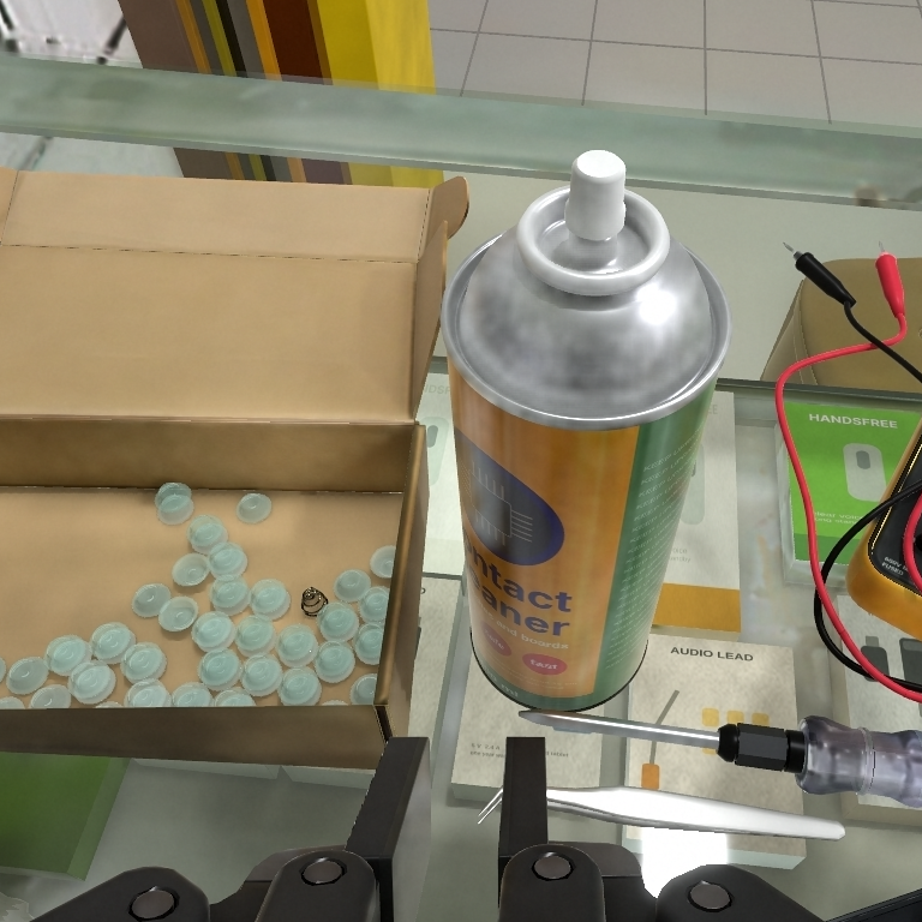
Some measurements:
Prompt: Are the gripper and the spray can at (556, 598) aligned to within 2 in?
Response: yes

Prompt: Nearer to the end effector: the spot at (569, 439) or the silver tweezers?
Response: Between the spot at (569, 439) and the silver tweezers, the end-of-arm tool is nearest to the spot at (569, 439).

Prompt: How far does the hand need to go straight ahead to be even with the clear handled screwdriver?
Response: Along the tool axis, the clear handled screwdriver sits beyond the tool tip by 4.5 in.

Prompt: How far is the spray can from where the picture was taken?
Response: Relative to the camera, the spray can sits at a depth of 9.3 in.

